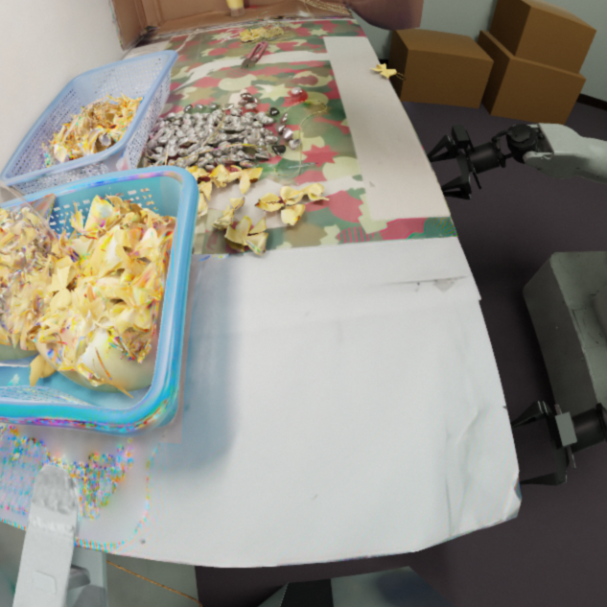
the pale grey strip at column 390, row 175 depth (from camera):
35.4 centimeters
the small light blue basket at column 81, row 82 distance from lens:
43.1 centimeters
z offset the point at column 582, row 277 from the point at column 392, row 178:
49.2 centimeters
